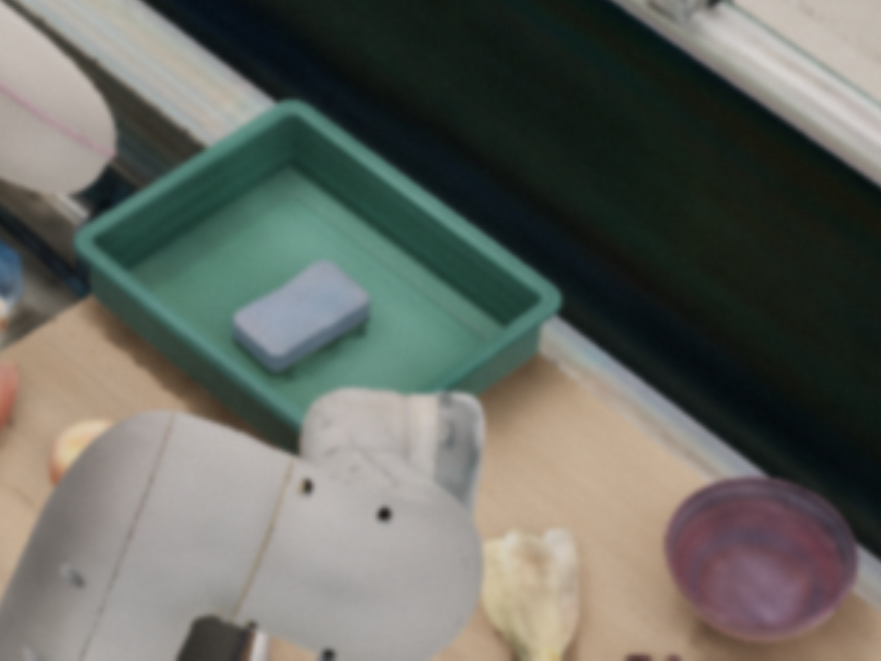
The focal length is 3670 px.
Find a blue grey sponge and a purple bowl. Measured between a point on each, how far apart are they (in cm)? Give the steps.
Blue grey sponge: pixel (271, 339), depth: about 310.7 cm
Purple bowl: pixel (770, 550), depth: about 298.5 cm
Gap across the image: about 44.0 cm
Depth gap = 310.7 - 298.5 = 12.2 cm
Distance = sqrt(gap across the image^2 + depth gap^2) = sqrt(44.0^2 + 12.2^2) = 45.7 cm
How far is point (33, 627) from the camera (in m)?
2.119
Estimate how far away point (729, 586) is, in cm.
296.4
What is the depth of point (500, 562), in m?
2.975
